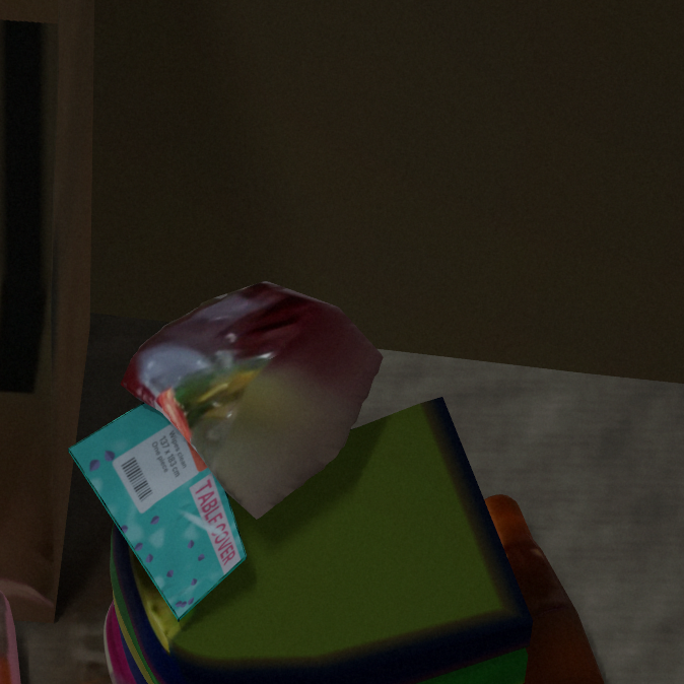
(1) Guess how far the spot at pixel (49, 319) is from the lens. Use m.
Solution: approximately 2.78 m
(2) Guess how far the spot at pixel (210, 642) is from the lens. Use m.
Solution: approximately 2.69 m
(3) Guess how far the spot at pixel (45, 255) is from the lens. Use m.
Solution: approximately 2.74 m
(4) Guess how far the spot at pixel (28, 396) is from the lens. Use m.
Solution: approximately 2.84 m
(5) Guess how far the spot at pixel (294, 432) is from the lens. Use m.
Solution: approximately 2.75 m
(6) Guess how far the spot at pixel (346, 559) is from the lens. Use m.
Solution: approximately 2.75 m
